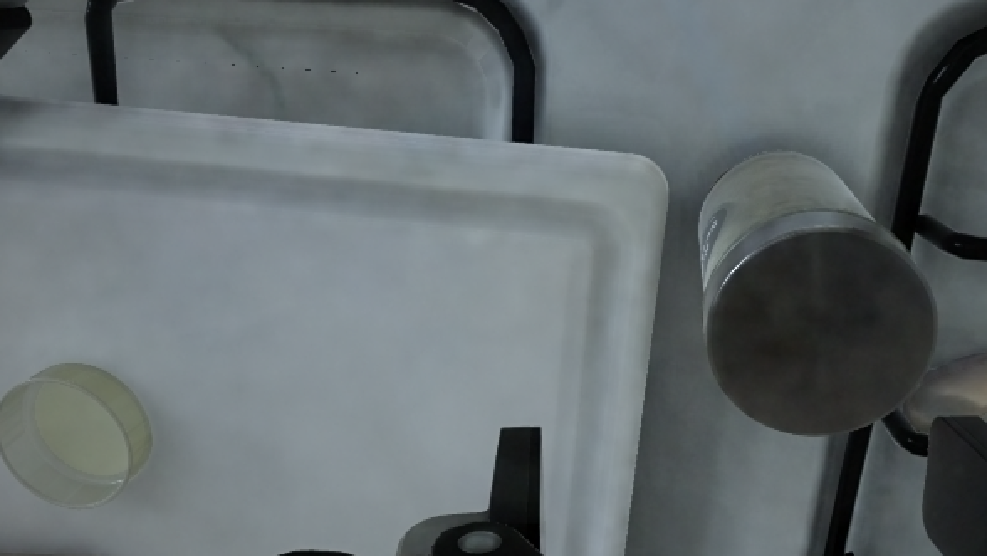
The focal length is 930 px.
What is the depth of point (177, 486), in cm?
28.2
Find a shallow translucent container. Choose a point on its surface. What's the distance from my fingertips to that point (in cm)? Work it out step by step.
Where the fingertips would meet: pixel (725, 457), depth ~ 16.5 cm
Shallow translucent container: pixel (91, 420), depth ~ 27.7 cm
Forward = object depth - fingertip depth = 27.7 - 16.5 = 11.2 cm
Right of the fingertips ~ -16.5 cm
Down from the fingertips ~ 0.3 cm
Straight-line distance = sqrt(forward**2 + right**2 + down**2) = sqrt(11.2**2 + (-16.5)**2 + 0.3**2) = 19.9 cm
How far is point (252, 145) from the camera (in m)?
0.239
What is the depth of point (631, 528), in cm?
31.4
